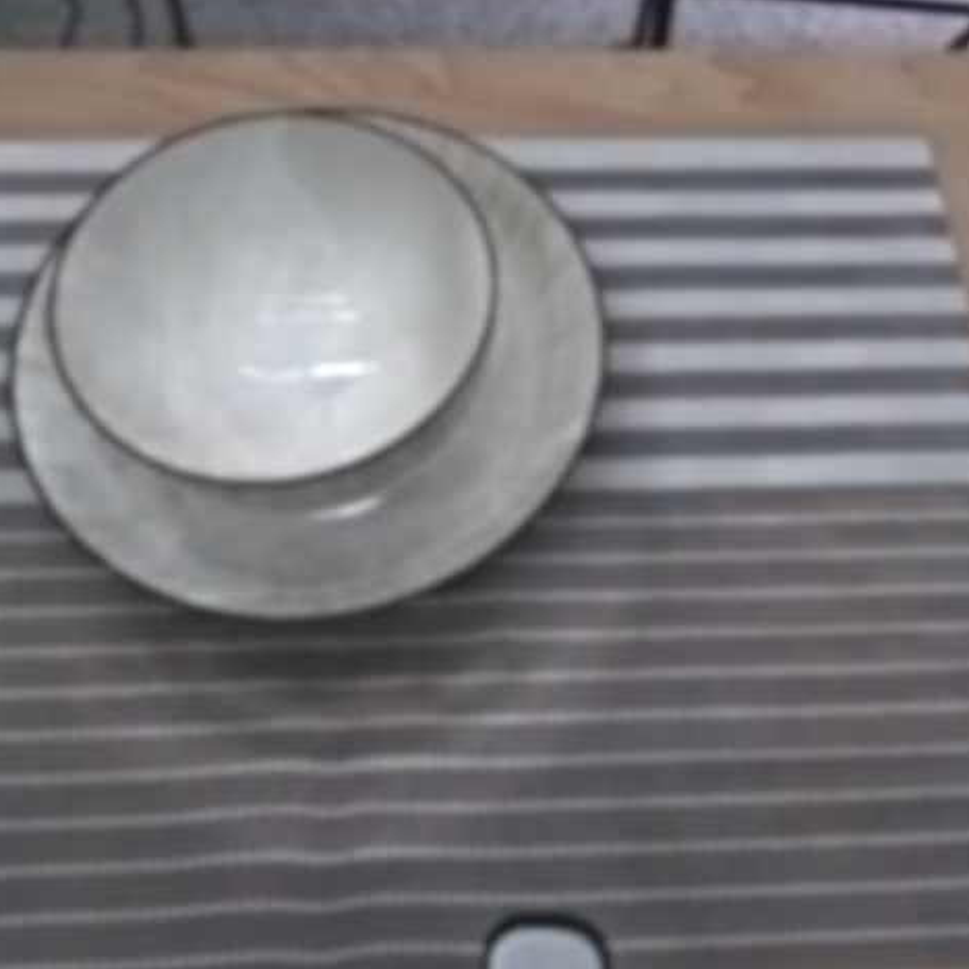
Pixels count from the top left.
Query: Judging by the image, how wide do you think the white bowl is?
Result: 11.6 centimetres
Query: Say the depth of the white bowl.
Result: 27.5 centimetres
